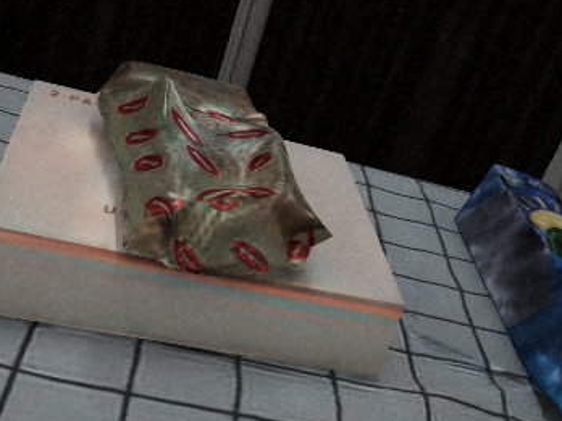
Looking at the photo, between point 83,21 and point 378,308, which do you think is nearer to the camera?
point 378,308

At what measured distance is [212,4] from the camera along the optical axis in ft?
3.522

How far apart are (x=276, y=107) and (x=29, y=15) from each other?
0.377 metres

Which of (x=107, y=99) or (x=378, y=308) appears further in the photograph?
(x=107, y=99)

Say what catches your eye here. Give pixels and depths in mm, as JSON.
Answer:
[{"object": "foil bag", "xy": [199, 137], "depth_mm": 411}, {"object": "blue box", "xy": [530, 229], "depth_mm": 495}]

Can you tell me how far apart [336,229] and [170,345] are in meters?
0.115

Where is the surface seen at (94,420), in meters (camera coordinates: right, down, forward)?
(-0.075, 0.085, 0.319)

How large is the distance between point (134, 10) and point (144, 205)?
2.381 feet

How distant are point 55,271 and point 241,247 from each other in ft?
0.273

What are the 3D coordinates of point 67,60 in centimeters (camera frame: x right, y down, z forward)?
(-26.5, -18.6, 97.7)

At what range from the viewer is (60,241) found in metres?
0.348

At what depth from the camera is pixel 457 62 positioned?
3.086 feet

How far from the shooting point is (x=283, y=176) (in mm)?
370

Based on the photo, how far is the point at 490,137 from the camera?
92.1cm

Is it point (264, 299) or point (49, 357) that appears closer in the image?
point (49, 357)

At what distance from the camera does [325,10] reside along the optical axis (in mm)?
1052

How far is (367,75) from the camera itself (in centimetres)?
102.8

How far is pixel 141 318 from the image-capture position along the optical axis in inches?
14.39
